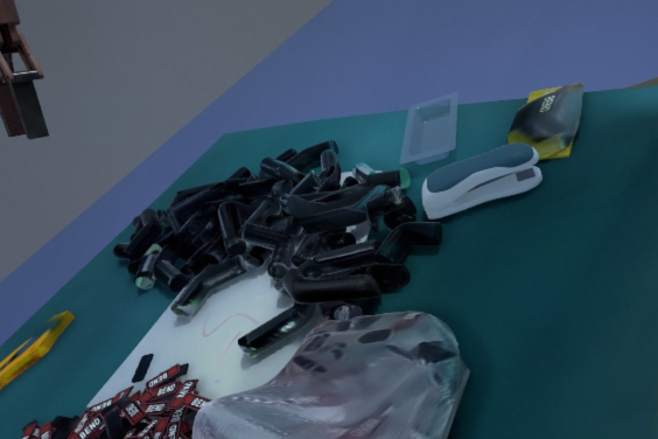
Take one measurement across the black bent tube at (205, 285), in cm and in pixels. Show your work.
True span: about 9.3 cm
Opposite edges: (172, 312), (242, 257)
Apparent span = sqrt((242 - 172)^2 + (312 - 257)^2) = 89 px
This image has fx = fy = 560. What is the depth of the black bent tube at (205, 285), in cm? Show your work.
Depth = focal length * true span / apparent span = 560 * 9.3 / 89 = 58.5 cm
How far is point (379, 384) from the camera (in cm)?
40.5
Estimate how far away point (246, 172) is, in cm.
79.3
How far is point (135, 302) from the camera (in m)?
0.672
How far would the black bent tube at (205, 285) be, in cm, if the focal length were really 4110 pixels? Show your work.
Depth = focal length * true span / apparent span = 4110 * 9.3 / 89 = 429.5 cm
